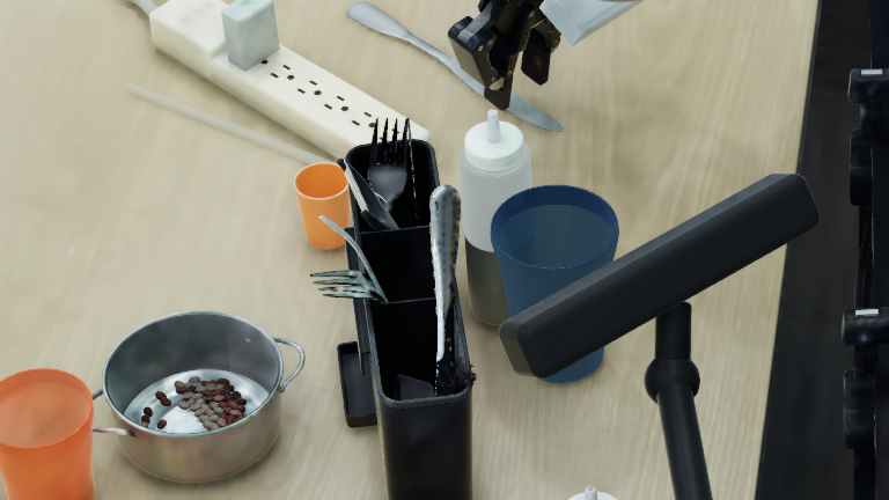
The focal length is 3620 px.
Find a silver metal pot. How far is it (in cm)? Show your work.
Position in the image: (217, 456)
Endpoints: (107, 358), (278, 429)
Size in the image = √((278 − 107)² + (429 − 358)²) = 185 px
True size ≈ 12.6 cm
Depth = focal length × true size / size in the image = 3620 × 12.6 / 185 = 246.6 cm
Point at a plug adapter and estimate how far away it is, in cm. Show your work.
Position in the image: (255, 46)
Endpoints: (224, 38), (277, 30)
Size in the image = √((277 − 224)² + (38 − 30)²) = 54 px
True size ≈ 4.1 cm
Depth = focal length × true size / size in the image = 3620 × 4.1 / 54 = 274.9 cm
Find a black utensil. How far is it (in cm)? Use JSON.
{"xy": [386, 222], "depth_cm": 244.5}
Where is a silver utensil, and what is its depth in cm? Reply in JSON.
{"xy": [389, 28], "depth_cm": 277.1}
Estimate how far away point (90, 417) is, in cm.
236.2
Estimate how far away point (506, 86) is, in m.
2.651
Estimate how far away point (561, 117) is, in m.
2.687
